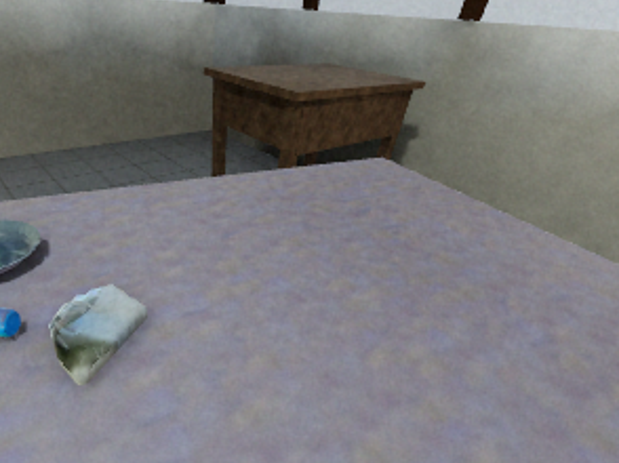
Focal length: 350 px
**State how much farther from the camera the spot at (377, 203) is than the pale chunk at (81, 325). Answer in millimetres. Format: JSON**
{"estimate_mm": 281}

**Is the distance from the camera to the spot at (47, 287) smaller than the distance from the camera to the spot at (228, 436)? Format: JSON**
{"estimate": false}

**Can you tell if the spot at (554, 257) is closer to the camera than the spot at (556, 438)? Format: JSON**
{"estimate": false}

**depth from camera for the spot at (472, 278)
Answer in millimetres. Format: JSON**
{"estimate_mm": 343}

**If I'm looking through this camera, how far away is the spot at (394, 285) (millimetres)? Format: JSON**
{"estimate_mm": 311}

